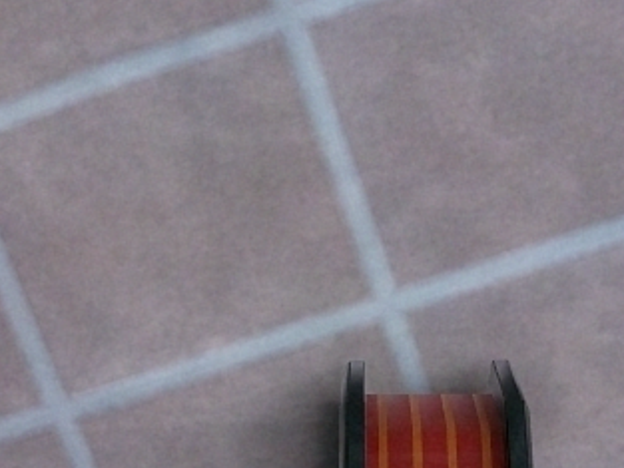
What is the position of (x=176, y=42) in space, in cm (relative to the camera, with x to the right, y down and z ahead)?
(-1.7, -2.4, 16.6)

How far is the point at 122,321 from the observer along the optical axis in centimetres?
17.3

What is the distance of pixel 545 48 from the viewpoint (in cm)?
16.4

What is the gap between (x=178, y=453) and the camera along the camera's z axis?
6.95 inches

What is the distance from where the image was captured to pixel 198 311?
0.17 meters

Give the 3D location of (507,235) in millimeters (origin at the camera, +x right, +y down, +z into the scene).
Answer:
(26, 0, 169)

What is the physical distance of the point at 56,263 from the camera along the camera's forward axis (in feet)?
0.56

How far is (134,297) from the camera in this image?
0.17 meters

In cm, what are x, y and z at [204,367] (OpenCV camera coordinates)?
(-1.5, 1.8, 17.4)

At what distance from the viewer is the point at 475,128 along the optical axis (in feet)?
0.55

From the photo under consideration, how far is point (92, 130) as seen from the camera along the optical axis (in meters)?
0.17

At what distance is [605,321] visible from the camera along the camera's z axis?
170mm
